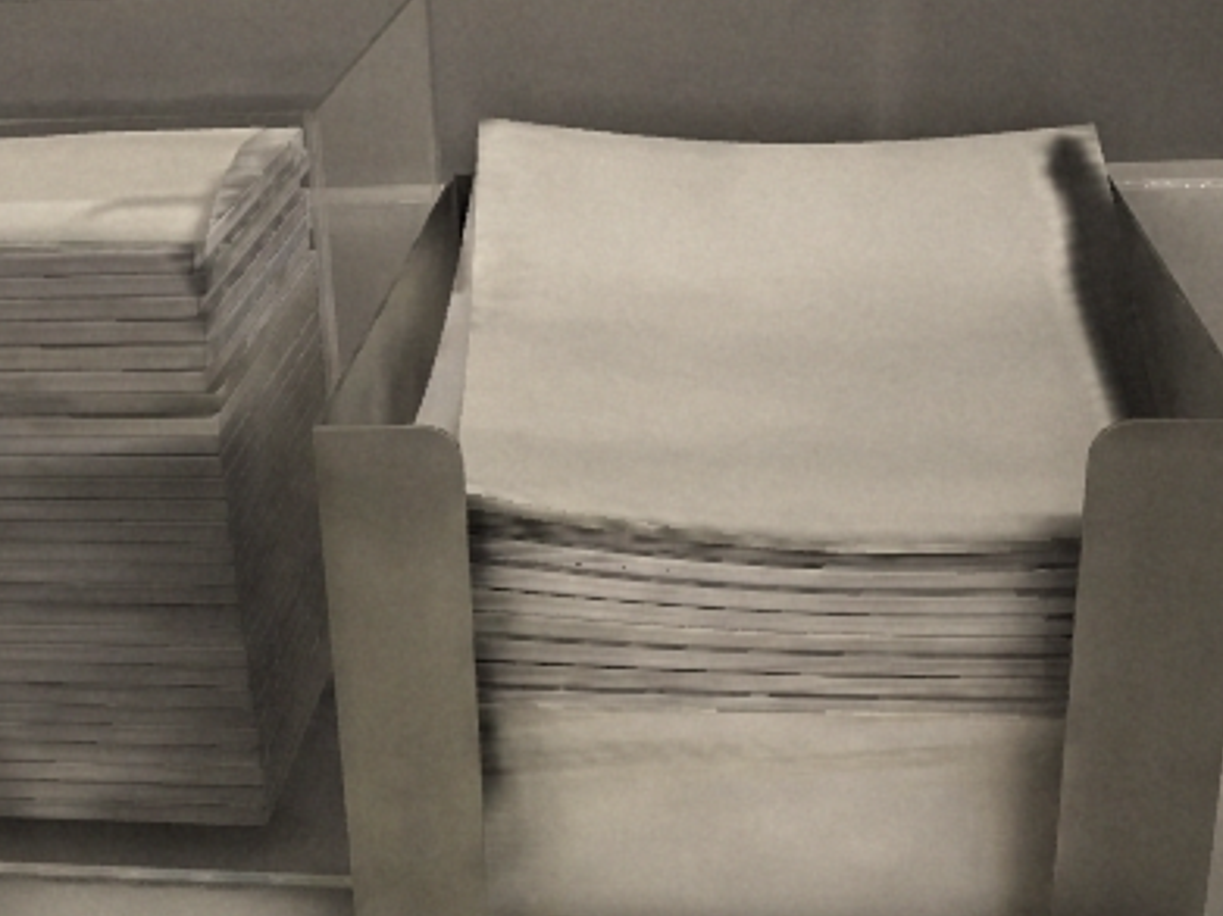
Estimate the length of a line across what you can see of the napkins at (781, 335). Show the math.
True size ≈ 12.3 cm
Edge pixels: (469, 331), (1140, 341)
Size in the image = √((1140 − 469)² + (341 − 331)²) = 671 px
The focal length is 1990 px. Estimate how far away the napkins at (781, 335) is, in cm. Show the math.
Depth = focal length × true size / size in the image = 1990 × 12.3 / 671 = 36.5 cm
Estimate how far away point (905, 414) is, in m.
0.353
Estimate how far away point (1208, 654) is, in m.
0.303
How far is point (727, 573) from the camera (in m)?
0.322
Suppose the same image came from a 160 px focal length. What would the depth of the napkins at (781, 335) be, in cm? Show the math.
Depth = focal length × true size / size in the image = 160 × 12.3 / 671 = 2.9 cm
